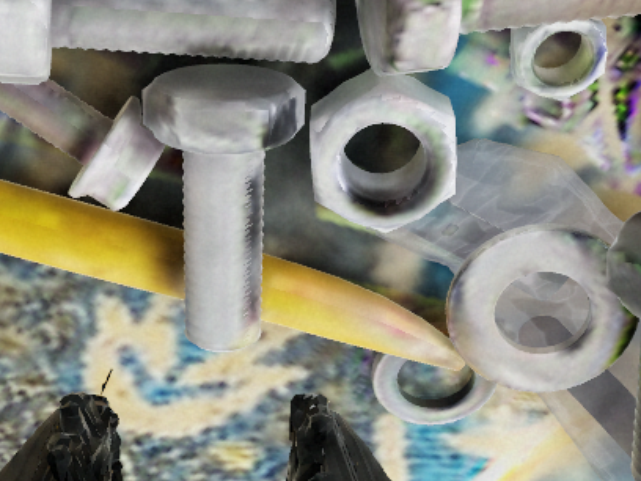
distance from camera to the spot at pixel 253,480? Answer: Approximately 6.7 inches.
At what distance from the camera does the yellow stick located at 120,238 appear? Answer: It's about 5.2 inches away.
From the camera, how far is the spot at pixel 293,326? Answer: Maybe 5.5 inches.
